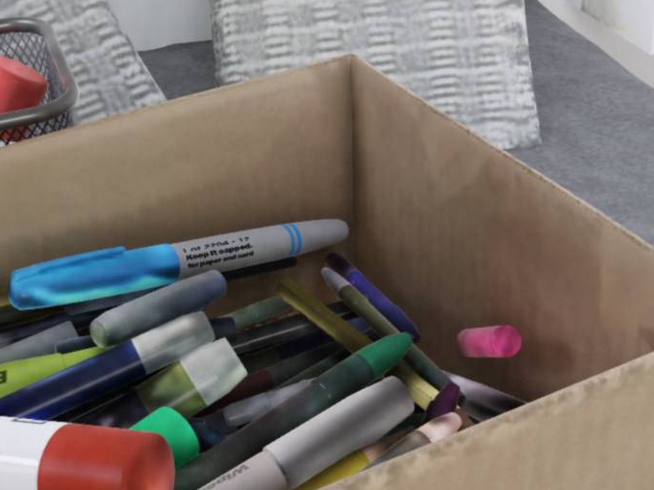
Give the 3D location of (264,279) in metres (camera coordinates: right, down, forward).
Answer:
(-0.024, 0.013, 0.473)

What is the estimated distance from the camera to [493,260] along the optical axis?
392mm

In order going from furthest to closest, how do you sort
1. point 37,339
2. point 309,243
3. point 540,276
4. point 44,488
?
point 309,243 → point 37,339 → point 540,276 → point 44,488

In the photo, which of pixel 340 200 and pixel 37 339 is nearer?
pixel 37 339

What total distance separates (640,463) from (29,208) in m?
0.222

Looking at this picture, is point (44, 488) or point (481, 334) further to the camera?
point (481, 334)

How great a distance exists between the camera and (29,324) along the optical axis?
40.3 centimetres

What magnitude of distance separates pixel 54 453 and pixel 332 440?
75mm

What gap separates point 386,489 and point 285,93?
0.699 ft

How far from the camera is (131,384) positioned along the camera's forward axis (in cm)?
40.3

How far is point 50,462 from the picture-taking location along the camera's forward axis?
30.9cm

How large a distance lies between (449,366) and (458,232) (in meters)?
0.060

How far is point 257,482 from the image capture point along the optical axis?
0.326 metres

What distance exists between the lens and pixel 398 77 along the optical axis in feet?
5.319

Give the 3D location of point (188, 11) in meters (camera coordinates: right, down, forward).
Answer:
(-0.236, -0.398, 2.045)

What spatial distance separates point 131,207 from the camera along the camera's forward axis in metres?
0.429

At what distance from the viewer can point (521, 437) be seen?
26.9cm
